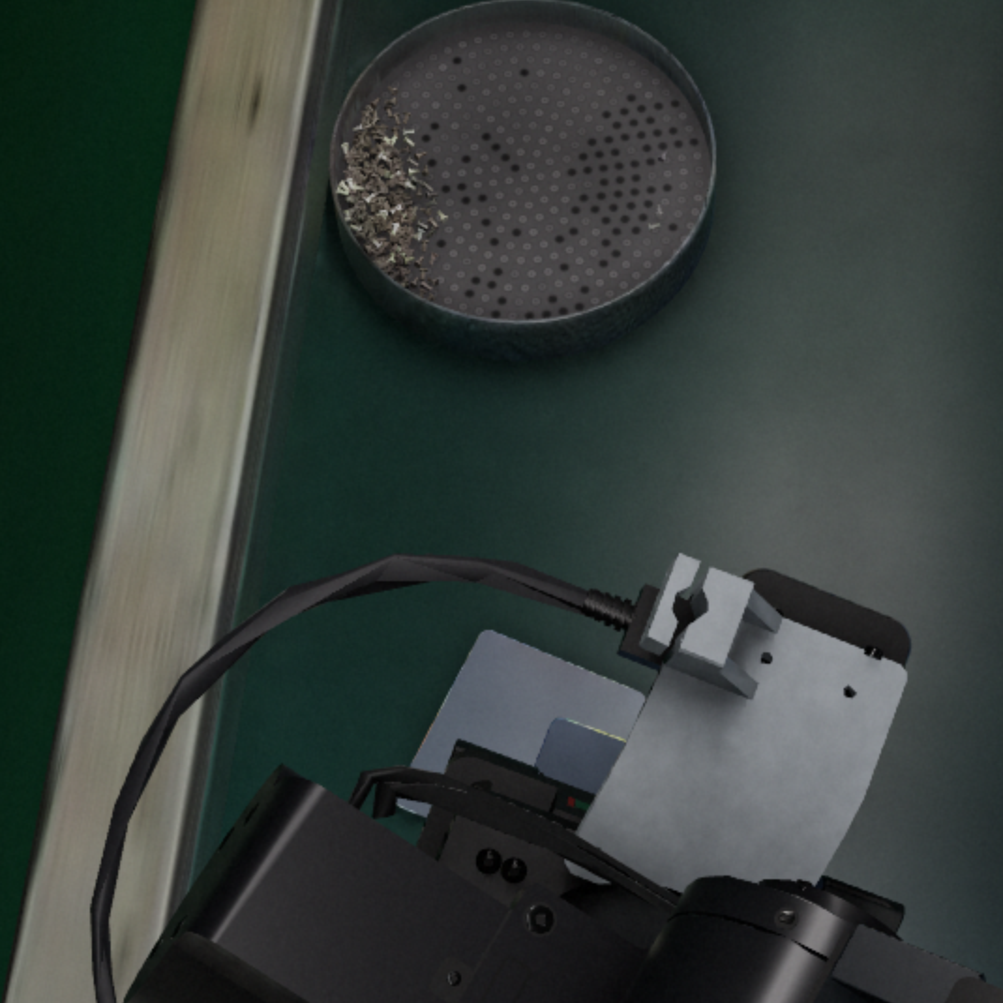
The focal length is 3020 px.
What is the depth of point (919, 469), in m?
0.985
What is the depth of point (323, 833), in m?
0.557
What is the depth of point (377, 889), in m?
0.557
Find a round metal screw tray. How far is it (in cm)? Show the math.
Location: (540, 75)
Endpoints: (329, 179), (715, 179)
Apparent span = 715 - 329 = 386 px
True span: about 13.0 cm
Depth = focal length * true span / apparent span = 3020 * 13.0 / 386 = 101.7 cm
